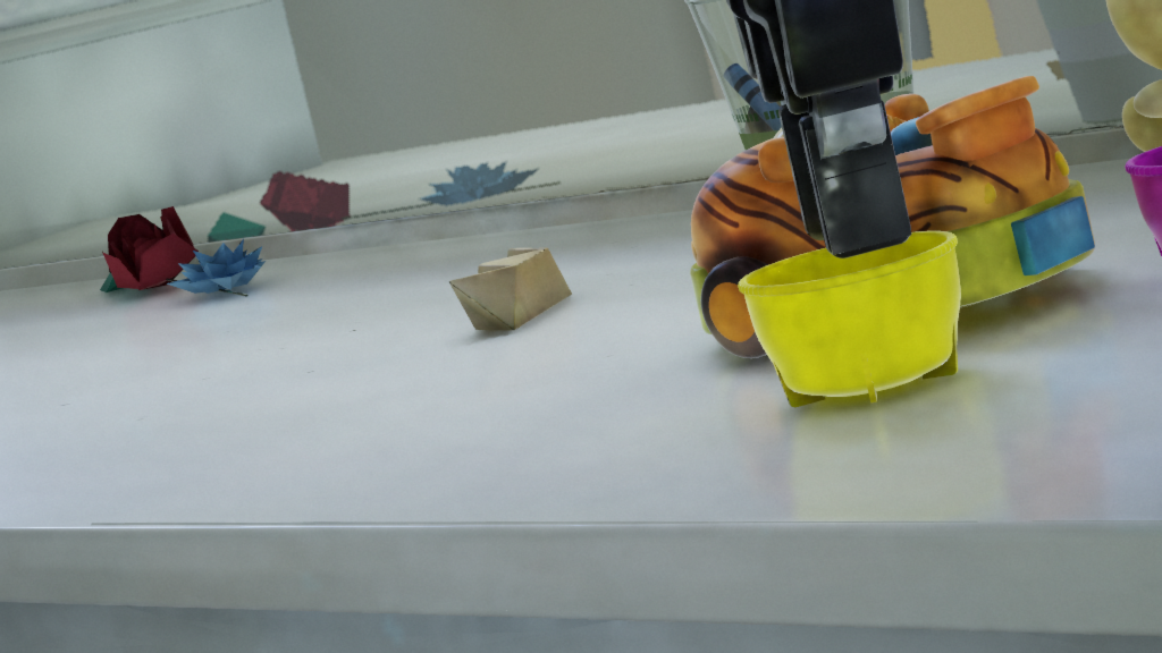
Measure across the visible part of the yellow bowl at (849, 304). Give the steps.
True size ≈ 5.3 cm
Edge pixels: (759, 341), (959, 305)
Apparent size = √((959 - 759)² + (341 - 305)²) = 203 px
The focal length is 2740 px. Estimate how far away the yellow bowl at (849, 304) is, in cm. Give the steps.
Distance from the camera = focal length · true size / apparent size = 2740 · 5.3 / 203 = 71.5 cm
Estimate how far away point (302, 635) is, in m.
0.78
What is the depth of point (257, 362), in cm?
106.0
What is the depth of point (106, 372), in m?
1.14
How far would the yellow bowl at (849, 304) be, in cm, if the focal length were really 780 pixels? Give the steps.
Distance from the camera = focal length · true size / apparent size = 780 · 5.3 / 203 = 20.4 cm
